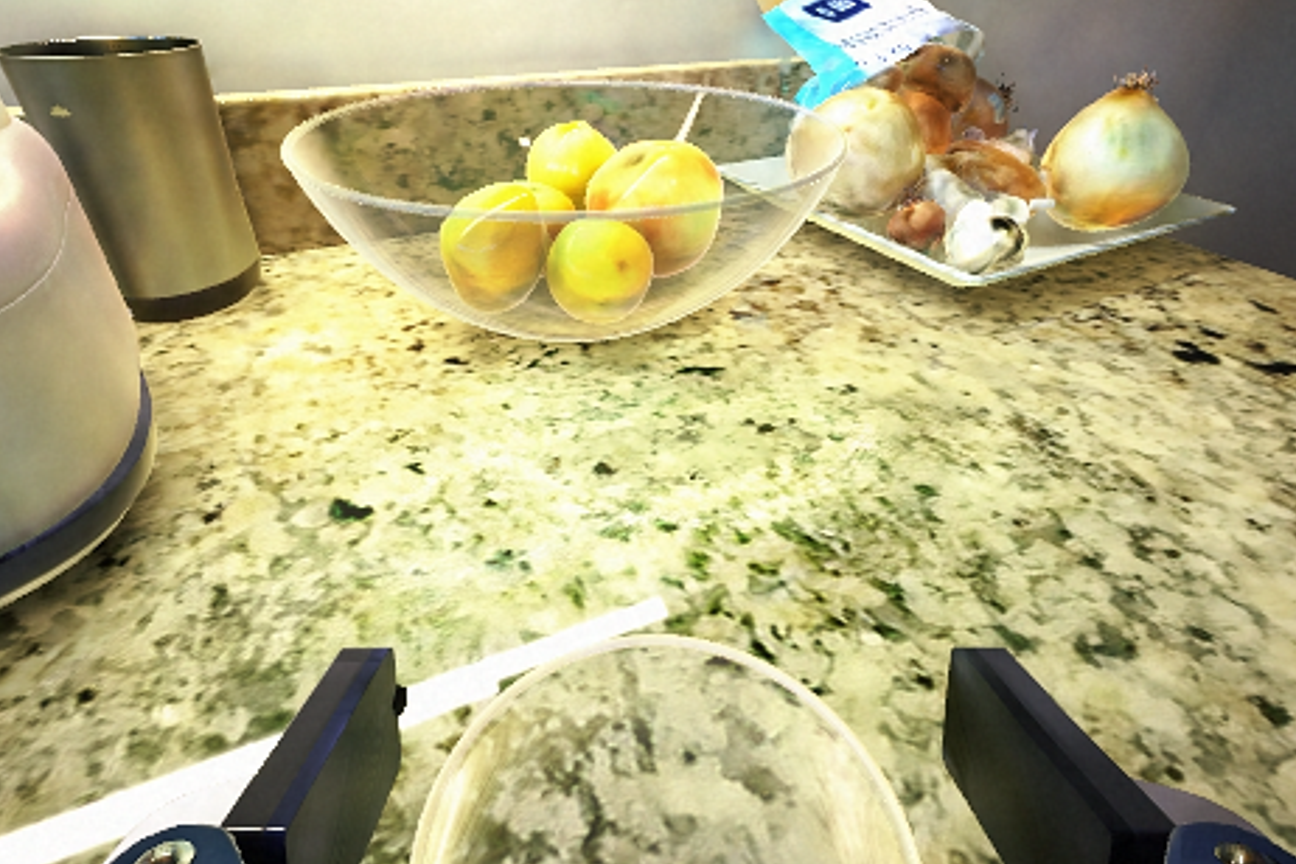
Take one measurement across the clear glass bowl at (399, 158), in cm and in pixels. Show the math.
Actual size ~ 21.7 cm
Opposite edges: (319, 210), (812, 210)
Size in the image = 812 - 319 = 493 px
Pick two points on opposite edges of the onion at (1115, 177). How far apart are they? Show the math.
Actual size ~ 8.9 cm
Opposite edges: (1085, 108), (1136, 224)
Size in the image = sqrt((1136 - 1085)**2 + (224 - 108)**2) = 127 px
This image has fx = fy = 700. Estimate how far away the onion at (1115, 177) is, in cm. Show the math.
Distance = focal length * actual size / size in the image = 700 * 8.9 / 127 = 49.1 cm
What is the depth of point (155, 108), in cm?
36.0
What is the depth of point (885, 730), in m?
0.21
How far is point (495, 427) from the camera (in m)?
0.33
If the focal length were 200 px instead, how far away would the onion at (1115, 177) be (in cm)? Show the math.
Distance = focal length * actual size / size in the image = 200 * 8.9 / 127 = 14.0 cm
